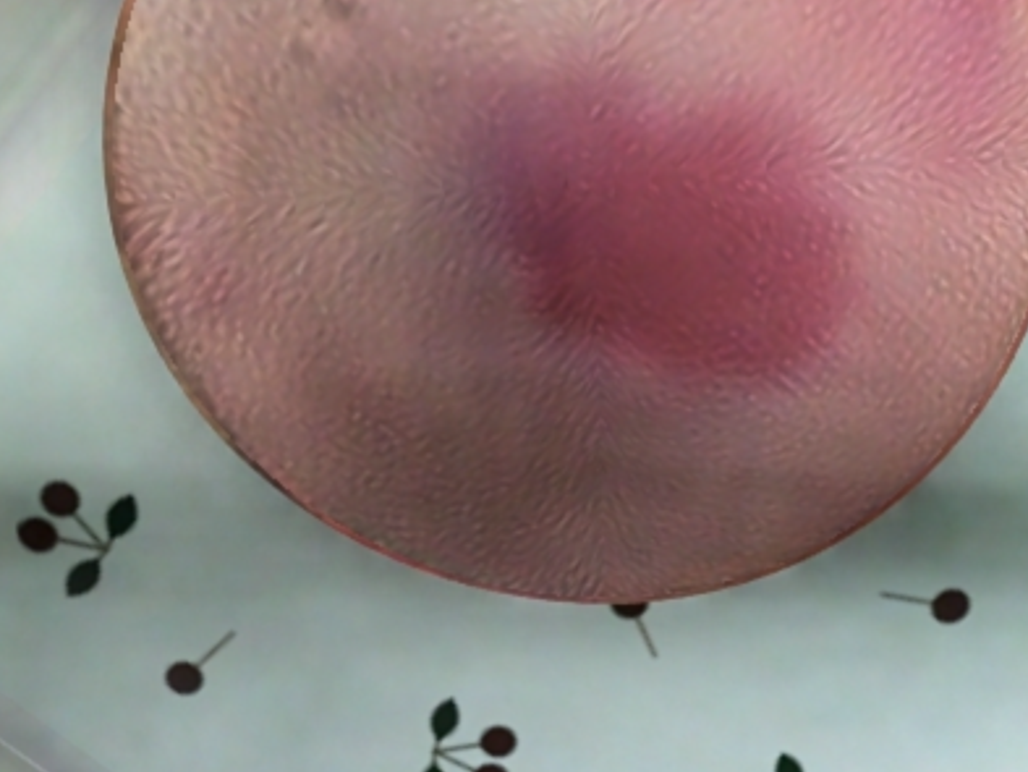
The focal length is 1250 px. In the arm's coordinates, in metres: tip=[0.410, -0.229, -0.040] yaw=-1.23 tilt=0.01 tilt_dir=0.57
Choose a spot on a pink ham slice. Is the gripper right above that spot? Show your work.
Pink ham slice: at (749, 158)
Going straight down, the gripper lands at: (516, 542)
Error right in the image: about 0.020 m
Error up in the image: about 0.039 m
Image right, in the arm's axes = (cos(yaw), sin(yaw)) = (cos(-1.23), sin(-1.23)) = (0.334, -0.942)
Image up, in the arm's axes = (-sin(yaw), cos(yaw)) = (0.942, 0.334)
Move = error right * image right + error up * image up = 0.020 * (0.334, -0.942) + 0.039 * (0.942, 0.334) = (0.043, -0.006) m
Target = tip + move = (0.410, -0.229) + (0.043, -0.006) = (0.453, -0.235) m
Length of the move = sqrt(0.043^2 + (-0.006)^2) = 0.043 m
Lined up (within 0.02 m)? 0.043 >= 0.02, so no
